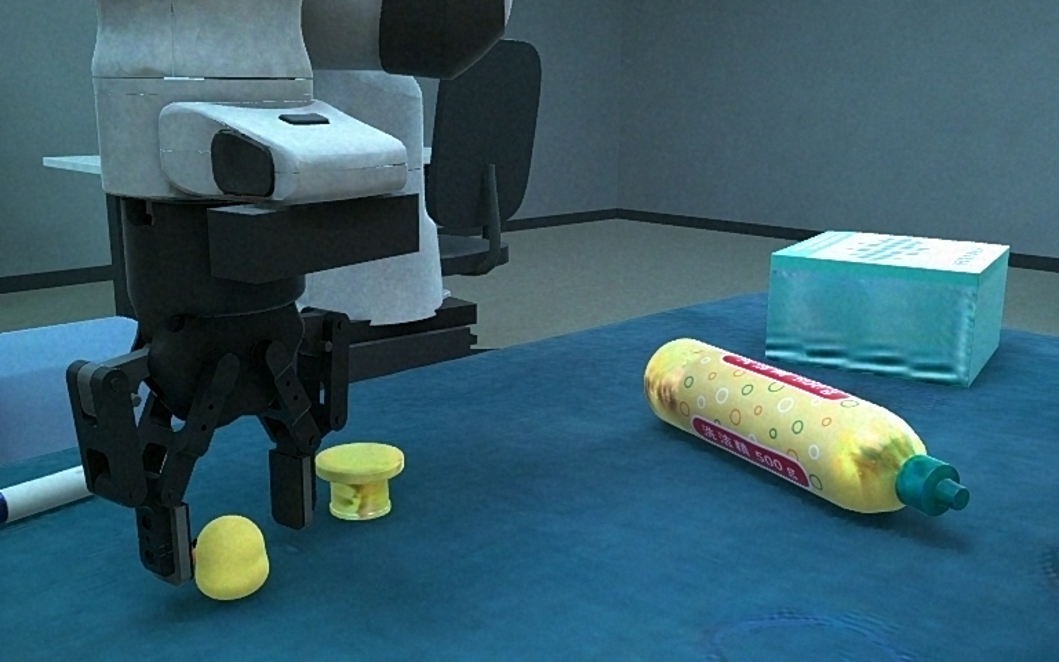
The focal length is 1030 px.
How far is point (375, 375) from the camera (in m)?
0.957
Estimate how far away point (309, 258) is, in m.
0.391
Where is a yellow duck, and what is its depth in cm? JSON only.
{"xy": [236, 555], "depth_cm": 46.2}
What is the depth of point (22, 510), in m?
0.551
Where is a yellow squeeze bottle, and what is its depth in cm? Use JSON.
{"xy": [797, 418], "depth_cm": 58.0}
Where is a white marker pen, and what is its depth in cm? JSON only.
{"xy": [33, 495], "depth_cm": 55.5}
